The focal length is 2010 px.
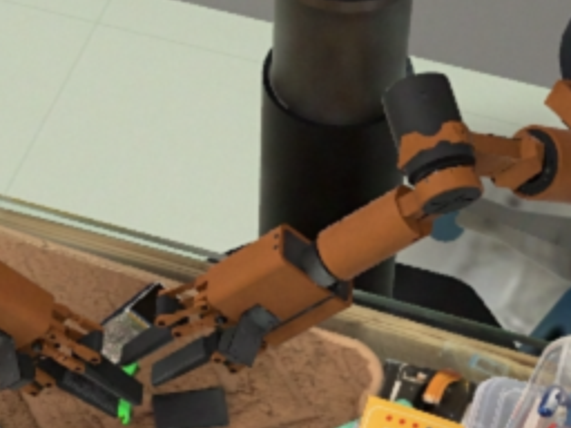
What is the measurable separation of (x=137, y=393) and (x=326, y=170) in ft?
1.563

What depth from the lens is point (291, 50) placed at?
1979 millimetres

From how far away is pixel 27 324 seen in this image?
1569 mm

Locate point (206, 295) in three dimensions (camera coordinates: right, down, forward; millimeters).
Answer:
(-63, 65, 1599)

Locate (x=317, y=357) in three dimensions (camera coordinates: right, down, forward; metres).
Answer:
(0.030, 0.133, 1.857)

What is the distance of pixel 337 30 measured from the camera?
6.323 ft

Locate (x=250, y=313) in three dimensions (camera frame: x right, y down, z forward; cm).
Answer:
(-2.7, 7.9, 159.6)

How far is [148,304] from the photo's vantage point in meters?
1.876

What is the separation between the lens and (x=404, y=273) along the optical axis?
265.1 cm

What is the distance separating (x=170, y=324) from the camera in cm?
162.2

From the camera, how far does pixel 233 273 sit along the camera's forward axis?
158.3 cm

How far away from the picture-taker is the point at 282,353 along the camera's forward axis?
73.18 inches

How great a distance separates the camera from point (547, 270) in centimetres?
308.6
